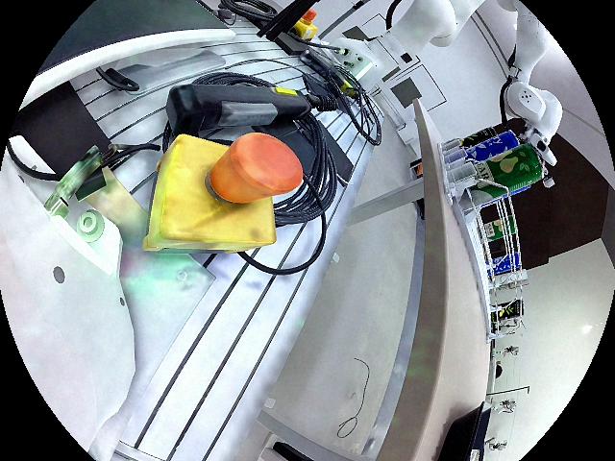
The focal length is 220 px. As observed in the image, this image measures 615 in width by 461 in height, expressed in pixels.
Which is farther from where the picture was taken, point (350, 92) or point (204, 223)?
point (350, 92)

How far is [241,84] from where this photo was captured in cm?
24.0

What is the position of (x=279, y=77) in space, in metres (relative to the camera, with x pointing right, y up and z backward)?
(-0.050, 0.273, -0.314)

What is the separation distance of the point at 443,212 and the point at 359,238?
152.9 cm

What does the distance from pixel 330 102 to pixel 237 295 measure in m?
0.300

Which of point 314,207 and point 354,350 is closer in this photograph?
point 314,207

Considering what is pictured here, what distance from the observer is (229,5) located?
251mm

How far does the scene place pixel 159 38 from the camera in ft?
0.395

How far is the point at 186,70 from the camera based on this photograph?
0.187 meters

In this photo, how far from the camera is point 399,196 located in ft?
2.714

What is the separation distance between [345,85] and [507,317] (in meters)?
0.774

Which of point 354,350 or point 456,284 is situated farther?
point 354,350

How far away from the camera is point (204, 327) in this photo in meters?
0.147

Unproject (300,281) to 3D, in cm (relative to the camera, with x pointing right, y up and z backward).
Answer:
(-0.8, -5.5, -22.7)

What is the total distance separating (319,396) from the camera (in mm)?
1021

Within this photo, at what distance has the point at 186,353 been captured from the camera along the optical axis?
13.0cm

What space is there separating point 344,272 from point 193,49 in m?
1.431
